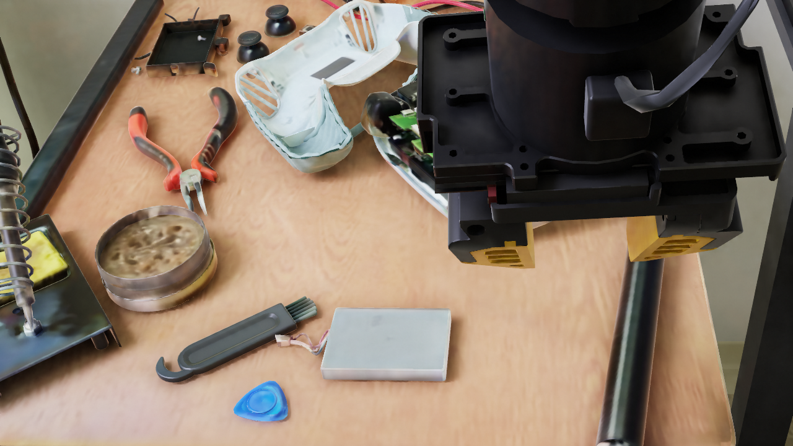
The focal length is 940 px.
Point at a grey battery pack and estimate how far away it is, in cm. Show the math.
Location: (403, 338)
Edges: (277, 343), (449, 344)
Span in pixels = sqrt((449 - 277)^2 + (344 - 343)^2) = 172 px
Real span: about 8.7 cm
Depth = focal length * real span / span in pixels = 940 * 8.7 / 172 = 47.5 cm
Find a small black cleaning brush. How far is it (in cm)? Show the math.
Location: (189, 357)
Edges: (158, 376), (315, 304)
Span in pixels = sqrt((315 - 158)^2 + (376 - 304)^2) = 173 px
Real span: about 8.6 cm
Depth = focal length * real span / span in pixels = 940 * 8.6 / 173 = 46.7 cm
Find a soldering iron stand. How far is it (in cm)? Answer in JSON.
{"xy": [64, 324], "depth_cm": 47.8}
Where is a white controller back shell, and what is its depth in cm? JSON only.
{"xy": [315, 60], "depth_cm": 65.4}
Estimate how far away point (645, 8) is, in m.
0.214
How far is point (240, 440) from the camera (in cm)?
43.3
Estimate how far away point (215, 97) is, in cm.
63.5
